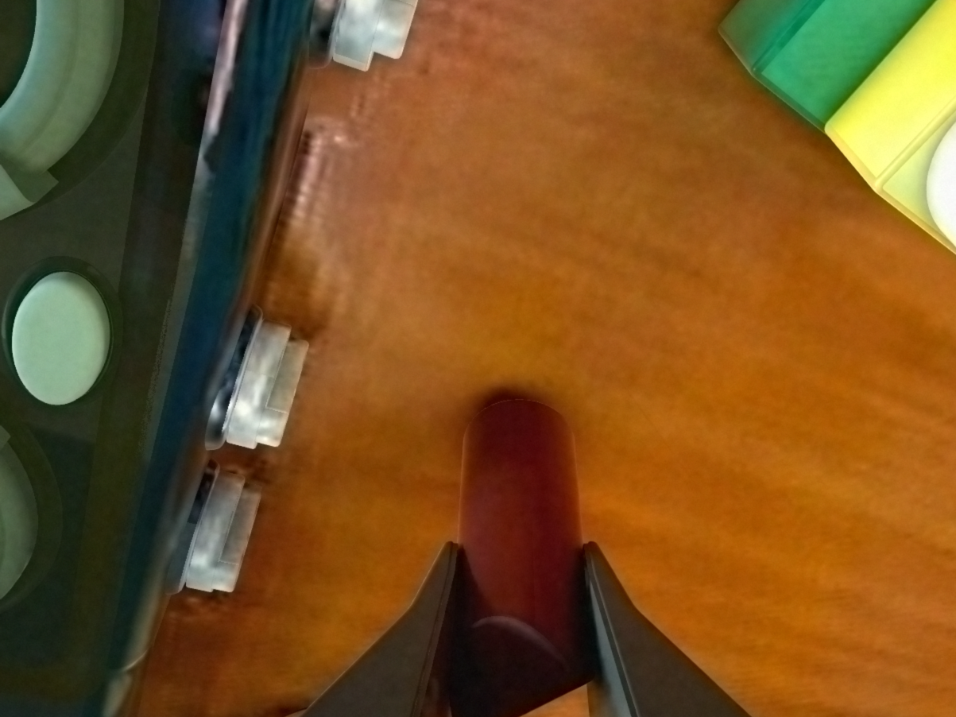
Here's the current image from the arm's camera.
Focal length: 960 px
- how far should the hand go to the side and up or down to be in front of the stove knob @ column 272, row 387
A rough figure will do. Spell it out.
- Left five centimetres; up four centimetres.
- Say the depth of the stove knob @ column 272, row 387. A rough figure will do. Spell it out.
- Twenty centimetres.
